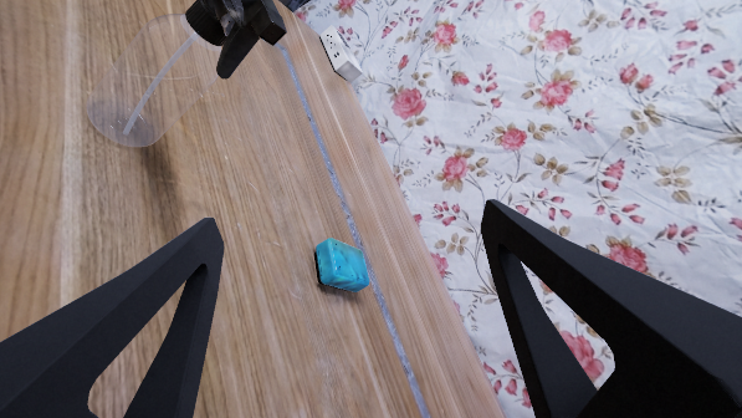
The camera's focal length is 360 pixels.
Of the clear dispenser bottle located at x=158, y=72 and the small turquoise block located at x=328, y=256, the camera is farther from the small turquoise block.
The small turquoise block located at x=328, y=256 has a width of 70 millimetres.
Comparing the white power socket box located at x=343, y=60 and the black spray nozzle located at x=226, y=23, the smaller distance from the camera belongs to the black spray nozzle.
